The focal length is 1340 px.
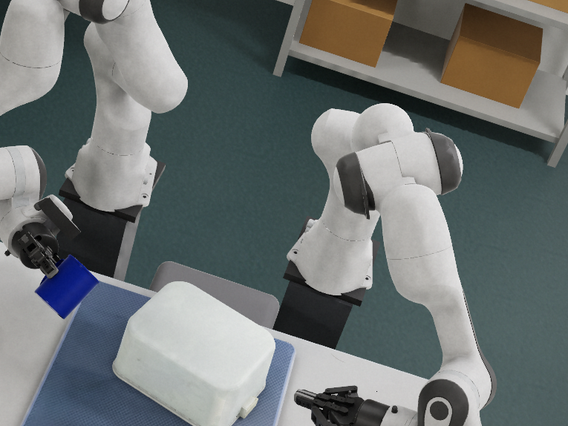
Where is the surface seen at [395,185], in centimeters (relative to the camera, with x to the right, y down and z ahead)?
(18.4, -4.6, 221.9)

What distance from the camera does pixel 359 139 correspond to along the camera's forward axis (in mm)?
2338

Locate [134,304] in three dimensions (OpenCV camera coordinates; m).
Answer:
(-0.289, 0.177, 2.579)

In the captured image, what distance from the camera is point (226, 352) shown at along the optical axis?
2.385 metres

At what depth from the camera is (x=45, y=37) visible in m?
2.270

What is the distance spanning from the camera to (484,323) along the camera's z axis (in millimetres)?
3996

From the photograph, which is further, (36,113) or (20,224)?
(36,113)

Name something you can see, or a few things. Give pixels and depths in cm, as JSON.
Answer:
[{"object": "blue cup", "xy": [68, 282], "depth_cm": 230.0}, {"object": "white box", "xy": [198, 362], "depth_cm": 234.9}]

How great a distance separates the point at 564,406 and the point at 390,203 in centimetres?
184.3

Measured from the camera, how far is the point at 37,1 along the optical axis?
2.258 metres

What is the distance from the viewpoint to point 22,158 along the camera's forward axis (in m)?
2.447

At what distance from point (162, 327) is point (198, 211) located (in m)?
1.669

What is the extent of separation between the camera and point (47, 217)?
2.452 metres

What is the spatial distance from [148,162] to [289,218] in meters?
1.260

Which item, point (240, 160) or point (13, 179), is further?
point (240, 160)

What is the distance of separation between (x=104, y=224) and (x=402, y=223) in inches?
33.50

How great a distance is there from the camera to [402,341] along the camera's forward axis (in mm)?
3848

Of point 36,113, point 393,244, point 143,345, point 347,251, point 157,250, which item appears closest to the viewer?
point 393,244
